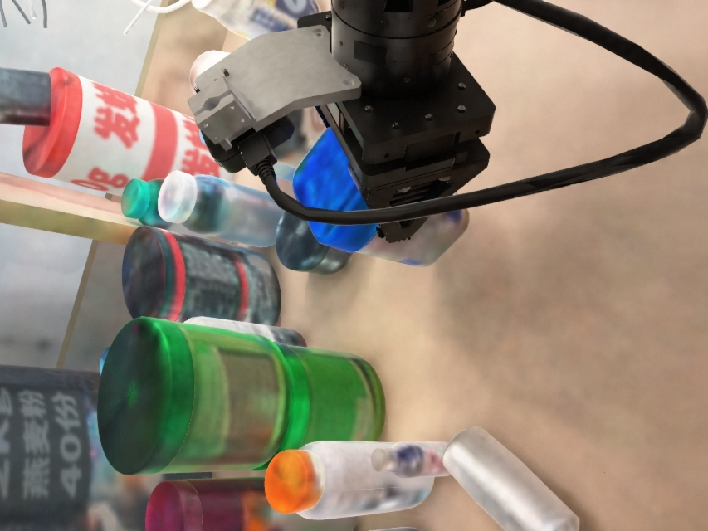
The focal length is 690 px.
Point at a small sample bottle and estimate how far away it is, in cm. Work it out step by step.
Location: (432, 460)
Edge pixels: (410, 441), (410, 477)
Size in the image = 477 - 441 = 36 px
Actual size: about 2.1 cm
Depth = focal length * actual size / size in the image = 690 * 2.1 / 36 = 40.2 cm
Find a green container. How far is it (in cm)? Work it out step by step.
Location: (243, 397)
Edge pixels: (220, 471), (234, 330)
Size in the image = sqrt((234 - 220)^2 + (471 - 330)^2) = 142 px
Actual size: about 8.7 cm
Depth = focal length * actual size / size in the image = 690 * 8.7 / 142 = 42.3 cm
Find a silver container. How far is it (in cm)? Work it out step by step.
Location: (490, 470)
Edge pixels: (487, 513), (530, 469)
Size in the image = sqrt((530 - 487)^2 + (513 - 469)^2) = 62 px
Actual size: about 3.4 cm
Depth = focal length * actual size / size in the image = 690 * 3.4 / 62 = 37.8 cm
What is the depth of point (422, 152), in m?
0.32
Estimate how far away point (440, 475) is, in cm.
43.1
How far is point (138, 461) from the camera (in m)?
0.39
